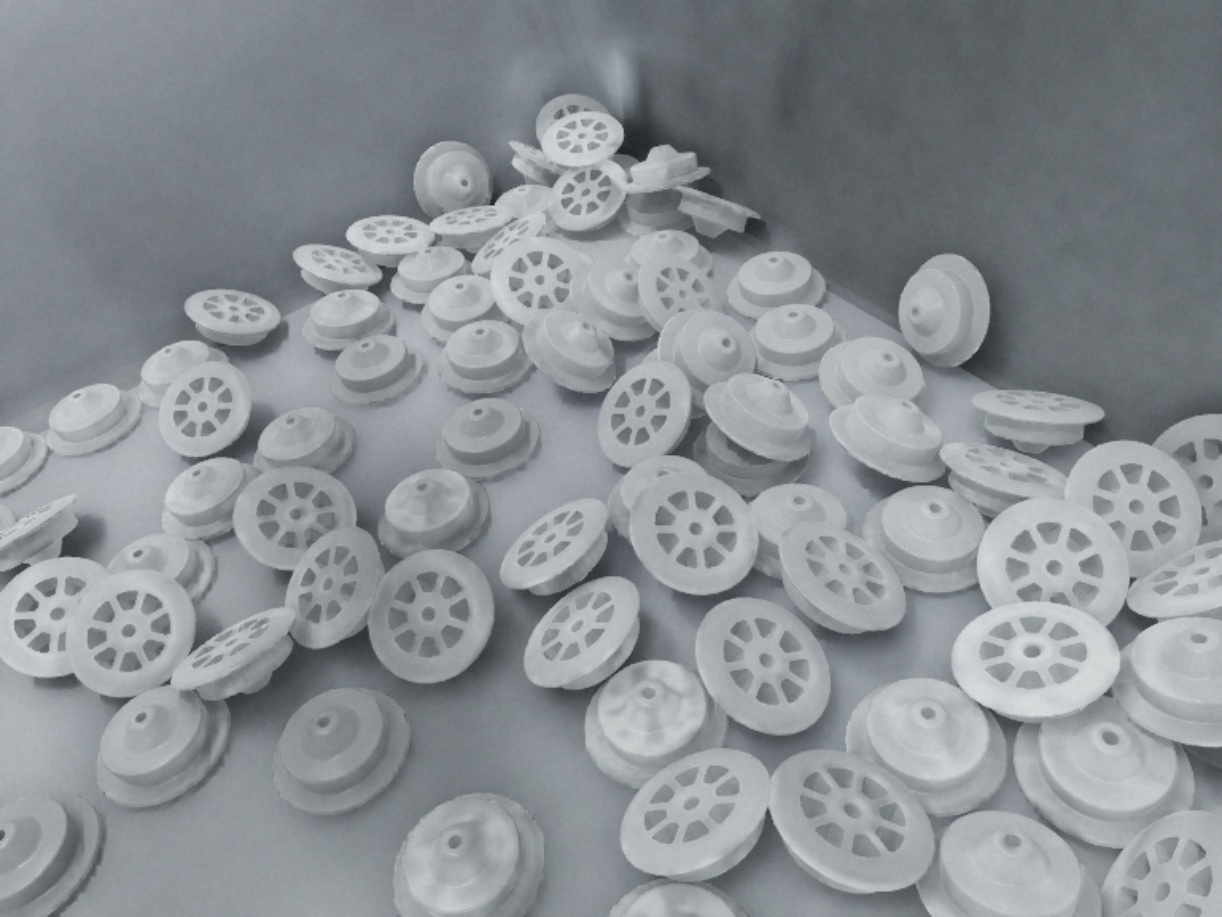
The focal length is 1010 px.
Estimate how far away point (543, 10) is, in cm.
35.8
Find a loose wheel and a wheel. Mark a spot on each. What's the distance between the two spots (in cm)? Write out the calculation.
Loose wheel: at (425, 615), depth ~ 21.4 cm
Wheel: at (551, 564), depth ~ 21.3 cm
Gap in the image plane ~ 2.9 cm
Depth gap = 21.4 - 21.3 = 0.1 cm
Total distance = sqrt(gap in the image plane**2 + depth gap**2) = sqrt(2.9**2 + 0.1**2) = 2.9 cm
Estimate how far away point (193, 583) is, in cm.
24.3
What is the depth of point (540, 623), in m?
0.215
